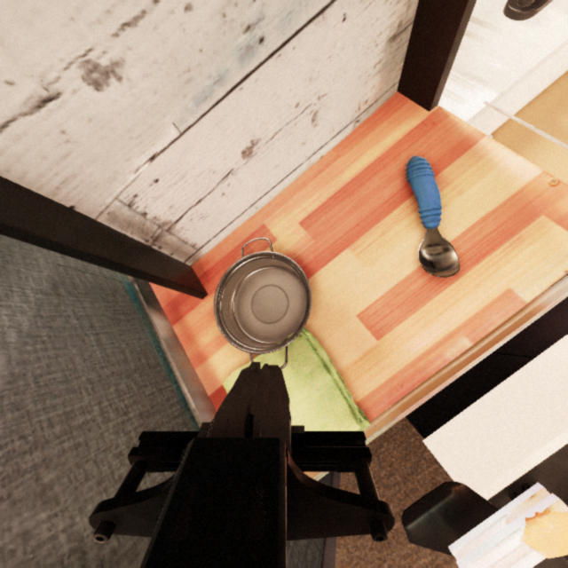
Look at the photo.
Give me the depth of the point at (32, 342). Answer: approximately 172 mm
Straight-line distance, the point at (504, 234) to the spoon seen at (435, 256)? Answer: approximately 61 mm
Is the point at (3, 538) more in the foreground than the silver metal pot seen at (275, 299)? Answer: yes
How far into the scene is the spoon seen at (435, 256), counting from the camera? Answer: approximately 208 mm
